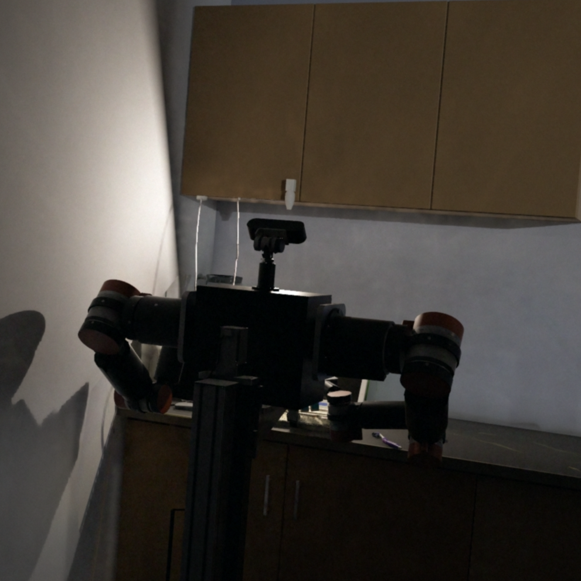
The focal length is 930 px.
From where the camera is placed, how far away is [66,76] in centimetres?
252.5

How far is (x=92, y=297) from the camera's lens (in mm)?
2748

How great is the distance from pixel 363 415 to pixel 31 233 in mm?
1004

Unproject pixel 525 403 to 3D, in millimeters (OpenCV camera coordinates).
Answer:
(780, 375, 3087)

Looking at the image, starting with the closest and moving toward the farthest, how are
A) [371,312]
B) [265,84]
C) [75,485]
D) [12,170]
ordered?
1. [12,170]
2. [75,485]
3. [265,84]
4. [371,312]

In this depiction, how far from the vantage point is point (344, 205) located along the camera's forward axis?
3056mm

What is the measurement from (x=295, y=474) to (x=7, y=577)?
0.85 metres

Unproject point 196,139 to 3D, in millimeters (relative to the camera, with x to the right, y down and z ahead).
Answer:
(-321, -514, 3166)

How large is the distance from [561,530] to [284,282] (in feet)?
4.45

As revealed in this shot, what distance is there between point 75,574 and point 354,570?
2.753 ft

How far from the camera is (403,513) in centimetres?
264.9

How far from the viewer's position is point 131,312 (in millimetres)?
2484

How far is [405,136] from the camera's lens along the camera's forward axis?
9.521 ft

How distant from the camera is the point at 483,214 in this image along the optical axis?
2914mm

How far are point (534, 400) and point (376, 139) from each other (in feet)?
3.30

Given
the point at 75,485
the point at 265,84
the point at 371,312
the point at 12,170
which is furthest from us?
the point at 371,312

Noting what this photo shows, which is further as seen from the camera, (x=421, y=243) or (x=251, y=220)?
(x=421, y=243)

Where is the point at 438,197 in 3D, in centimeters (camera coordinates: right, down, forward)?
(45.7, -28.5, 286.8)

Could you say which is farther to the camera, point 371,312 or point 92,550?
point 371,312

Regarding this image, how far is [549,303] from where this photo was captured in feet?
10.00

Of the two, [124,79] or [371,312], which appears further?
[371,312]

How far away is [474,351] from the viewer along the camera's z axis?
3.15 meters

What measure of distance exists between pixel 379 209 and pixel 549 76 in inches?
27.41
